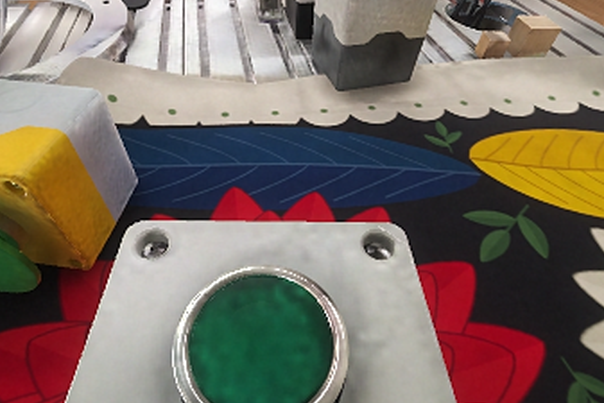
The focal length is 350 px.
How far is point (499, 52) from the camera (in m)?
0.34
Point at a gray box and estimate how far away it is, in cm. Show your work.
Location: (373, 34)
Edges: (313, 13), (429, 22)
Span in the image = √((429 − 313)² + (22 − 13)²) = 116 px
Actual span ≈ 9.8 cm
Depth = focal length × actual span / span in the image = 350 × 9.8 / 116 = 29.6 cm
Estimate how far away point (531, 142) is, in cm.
26.3
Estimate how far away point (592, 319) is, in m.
0.17
